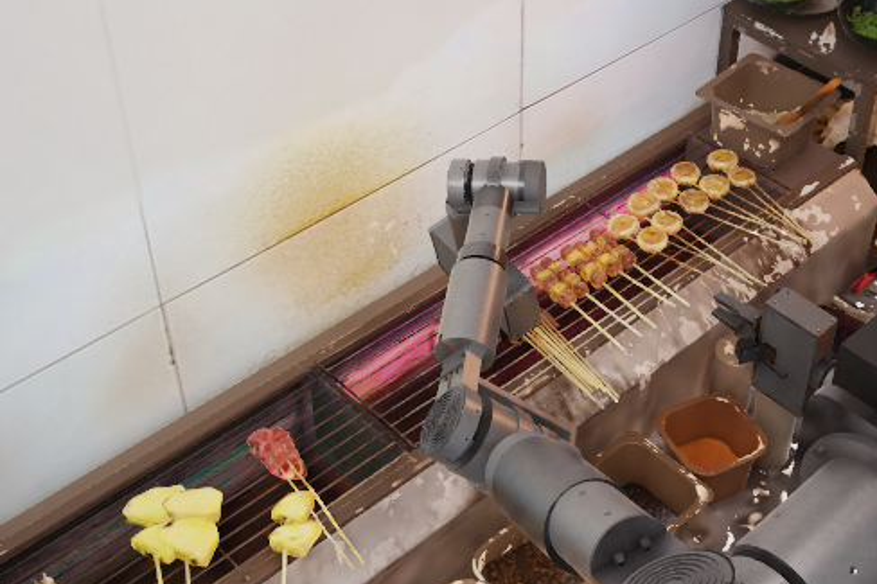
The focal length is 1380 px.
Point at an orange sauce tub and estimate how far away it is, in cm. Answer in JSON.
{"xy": [707, 421], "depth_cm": 194.4}
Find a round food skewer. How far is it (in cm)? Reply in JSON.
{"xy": [721, 185], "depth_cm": 205.0}
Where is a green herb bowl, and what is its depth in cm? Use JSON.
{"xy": [852, 6], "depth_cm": 219.9}
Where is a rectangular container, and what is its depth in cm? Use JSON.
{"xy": [741, 97], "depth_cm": 222.1}
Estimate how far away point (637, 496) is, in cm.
187.6
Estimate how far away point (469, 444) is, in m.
1.271
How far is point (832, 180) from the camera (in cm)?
212.5
